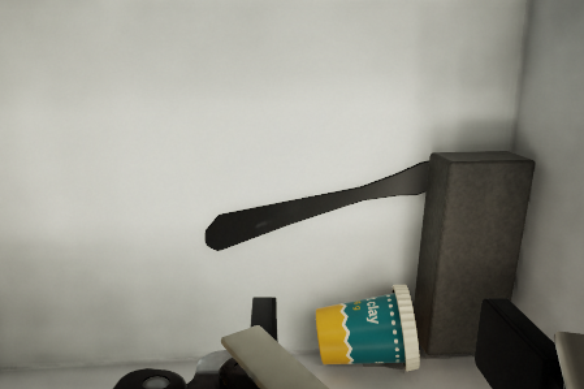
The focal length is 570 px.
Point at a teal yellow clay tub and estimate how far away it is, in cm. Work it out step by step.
Position in the image: (337, 329)
Edge pixels: (318, 340), (401, 328)
Size in the image = √((401 - 318)² + (340 - 328)²) = 84 px
Actual size ≈ 4.9 cm
Depth = focal length · actual size / size in the image = 570 · 4.9 / 84 = 33.2 cm
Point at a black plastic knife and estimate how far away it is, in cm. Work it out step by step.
Position in the image: (239, 228)
Edge pixels: (204, 236), (427, 173)
Size in the image = √((427 - 204)² + (236 - 173)²) = 232 px
Actual size ≈ 14.0 cm
Depth = focal length · actual size / size in the image = 570 · 14.0 / 232 = 34.4 cm
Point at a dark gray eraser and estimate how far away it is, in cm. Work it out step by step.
Position in the image: (488, 208)
Edge pixels: (461, 353), (483, 151)
Size in the image = √((483 - 461)² + (353 - 151)²) = 203 px
Actual size ≈ 12.3 cm
Depth = focal length · actual size / size in the image = 570 · 12.3 / 203 = 34.5 cm
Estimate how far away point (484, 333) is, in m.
0.161
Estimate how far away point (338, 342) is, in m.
0.338
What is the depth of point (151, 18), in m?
0.304
